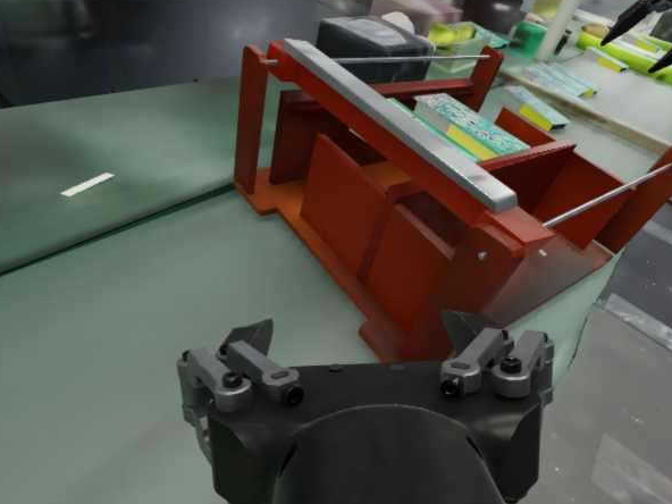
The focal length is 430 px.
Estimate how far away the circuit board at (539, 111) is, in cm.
98.3
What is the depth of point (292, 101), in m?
0.47
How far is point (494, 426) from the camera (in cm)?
10.8
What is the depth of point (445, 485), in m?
0.07
